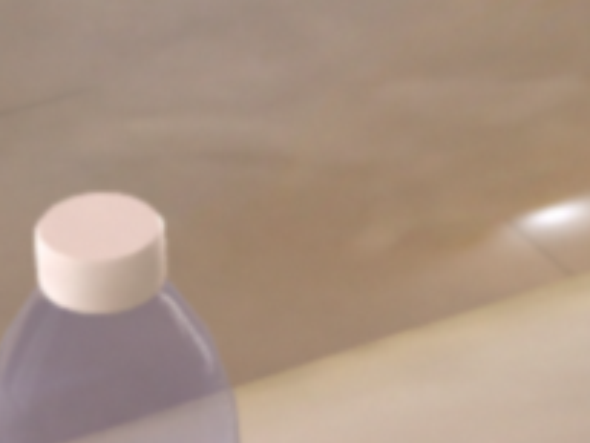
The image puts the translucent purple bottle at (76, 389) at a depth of 55.1 cm.
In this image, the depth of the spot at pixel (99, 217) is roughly 55.5 cm.
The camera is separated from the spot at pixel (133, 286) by 54.6 cm.
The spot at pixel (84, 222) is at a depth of 55.3 cm.
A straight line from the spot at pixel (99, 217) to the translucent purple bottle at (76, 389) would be 4.0 cm long.
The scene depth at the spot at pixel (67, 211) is 55.7 cm.
